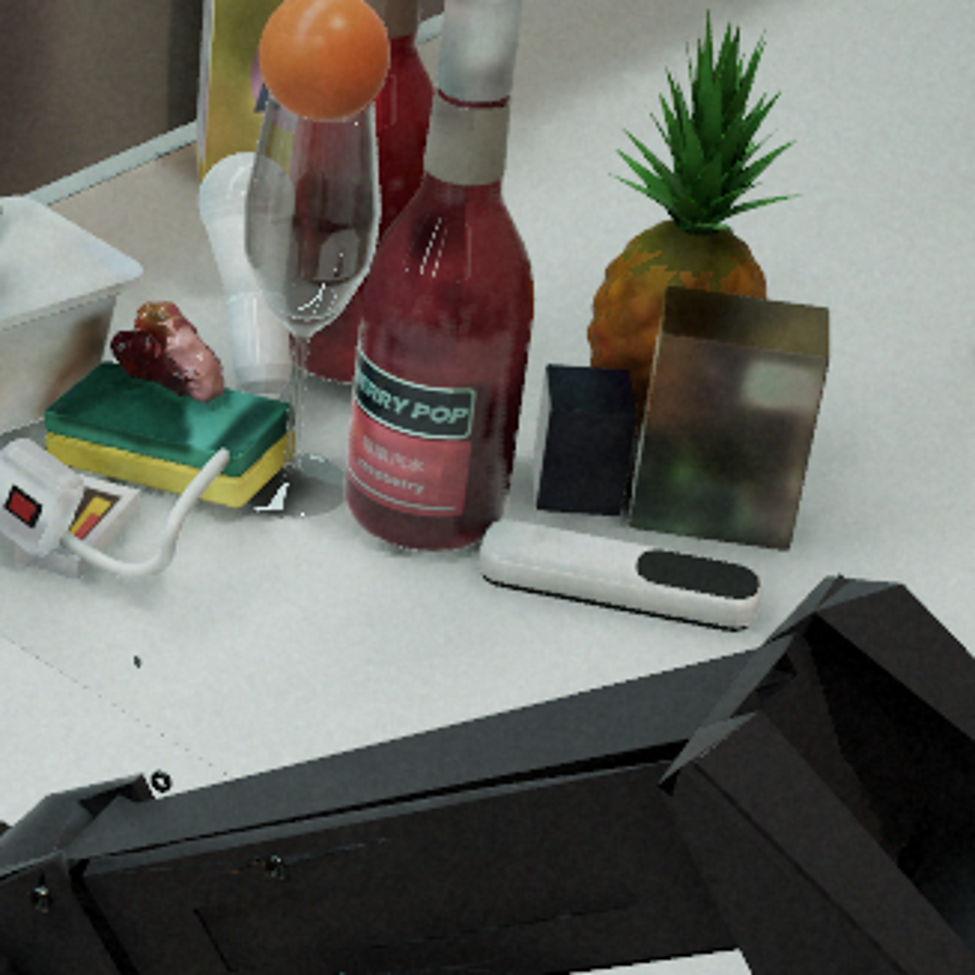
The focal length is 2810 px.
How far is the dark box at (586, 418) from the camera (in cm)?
139.5
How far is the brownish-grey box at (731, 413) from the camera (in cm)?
138.2
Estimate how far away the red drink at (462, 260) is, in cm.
128.7
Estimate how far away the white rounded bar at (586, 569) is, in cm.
131.1
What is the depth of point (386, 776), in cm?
62.8
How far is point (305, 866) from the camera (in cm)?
63.0
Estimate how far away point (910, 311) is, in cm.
159.7
